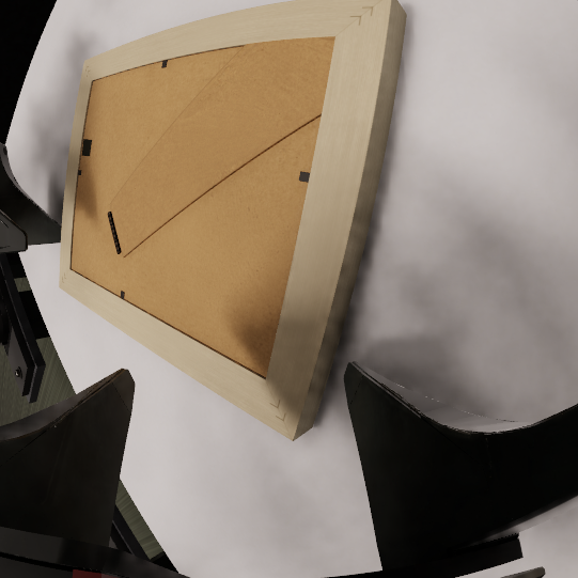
What's the z-distance of the spot at pixel (x=359, y=478) from the camera (cm)? Number only. 16.5
Which has the larger depth value, the spot at pixel (x=399, y=263) or the spot at pixel (x=552, y=175)? spot at pixel (x=399, y=263)
Could you work out the distance between the spot at pixel (x=399, y=263) and the spot at pixel (x=415, y=312) (cm)? Number only. 2.0
distance camera the spot at pixel (x=415, y=312)
Report lengths in cm. Number only. 14.7
please estimate depth for the spot at pixel (x=464, y=22)
Report lengths in cm. Number only. 12.0
